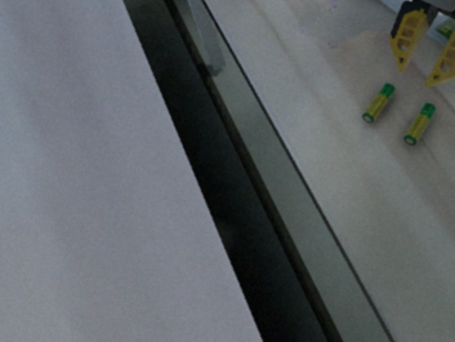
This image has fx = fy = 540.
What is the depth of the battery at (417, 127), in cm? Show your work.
True span ≈ 5.0 cm
Opposite edges: (407, 144), (431, 104)
Span in the image = √((431 - 407)² + (144 - 104)²) = 47 px
Distance = focal length × true span / span in the image = 540 × 5.0 / 47 = 57.4 cm
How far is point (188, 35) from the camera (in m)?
1.693
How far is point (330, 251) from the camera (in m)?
1.255
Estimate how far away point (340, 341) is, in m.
1.125
